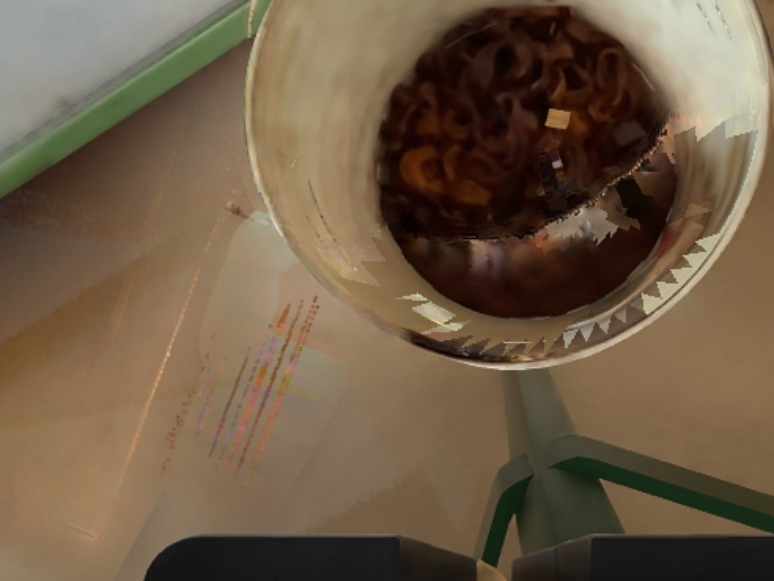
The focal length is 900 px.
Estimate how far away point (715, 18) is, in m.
0.46
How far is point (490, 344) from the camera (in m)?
0.48
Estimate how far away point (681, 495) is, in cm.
43.6
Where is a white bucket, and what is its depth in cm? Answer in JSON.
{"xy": [321, 70], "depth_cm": 49.9}
